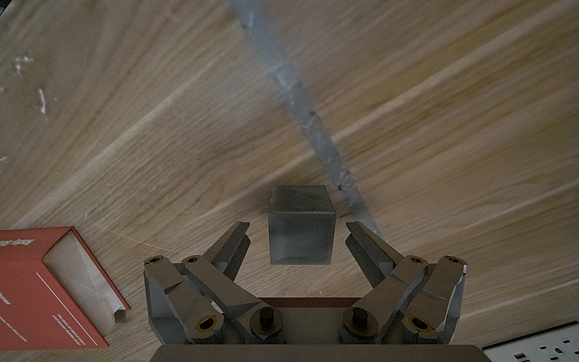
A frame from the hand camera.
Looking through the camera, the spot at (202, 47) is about 152 mm away.
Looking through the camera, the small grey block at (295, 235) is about 159 mm away.
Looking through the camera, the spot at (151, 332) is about 303 mm away.
